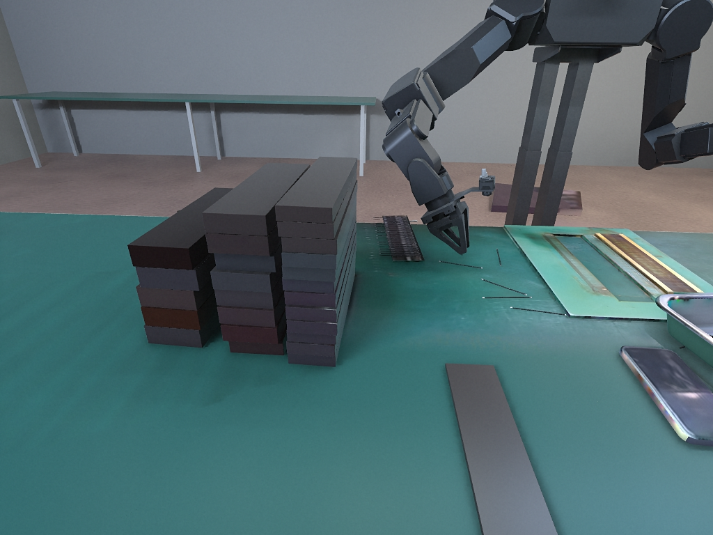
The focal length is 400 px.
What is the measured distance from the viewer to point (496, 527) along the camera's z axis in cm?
34.2

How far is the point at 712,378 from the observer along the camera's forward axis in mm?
517

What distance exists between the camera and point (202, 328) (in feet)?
1.825

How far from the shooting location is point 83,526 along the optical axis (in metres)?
0.344

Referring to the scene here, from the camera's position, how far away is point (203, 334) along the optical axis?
1.835ft

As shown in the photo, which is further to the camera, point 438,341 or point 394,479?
point 438,341

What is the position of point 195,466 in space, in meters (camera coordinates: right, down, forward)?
(-0.159, 0.196, 0.396)

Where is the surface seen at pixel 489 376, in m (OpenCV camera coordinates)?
(0.168, 0.138, 0.507)

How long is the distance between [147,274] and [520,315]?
1.804 ft

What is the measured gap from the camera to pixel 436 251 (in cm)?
85.6

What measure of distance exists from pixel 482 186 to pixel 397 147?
16.6 cm

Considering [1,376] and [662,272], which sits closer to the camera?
[1,376]

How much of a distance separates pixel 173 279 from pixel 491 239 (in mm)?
683

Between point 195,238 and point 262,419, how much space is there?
0.243 m

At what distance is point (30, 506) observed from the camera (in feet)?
1.178

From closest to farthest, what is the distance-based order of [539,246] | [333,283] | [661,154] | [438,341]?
[333,283] < [438,341] < [539,246] < [661,154]

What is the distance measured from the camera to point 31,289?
69.6 centimetres
